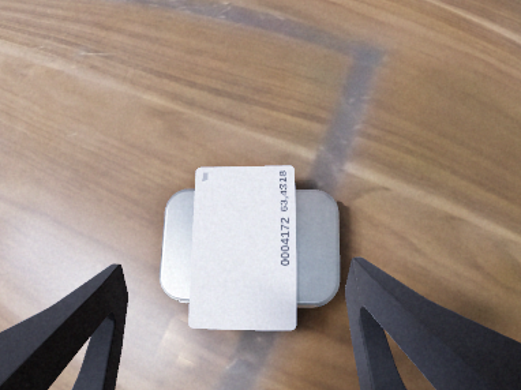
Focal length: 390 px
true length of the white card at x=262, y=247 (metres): 0.087
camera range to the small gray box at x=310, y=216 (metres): 0.202
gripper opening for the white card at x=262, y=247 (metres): 0.054
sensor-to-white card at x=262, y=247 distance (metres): 0.197
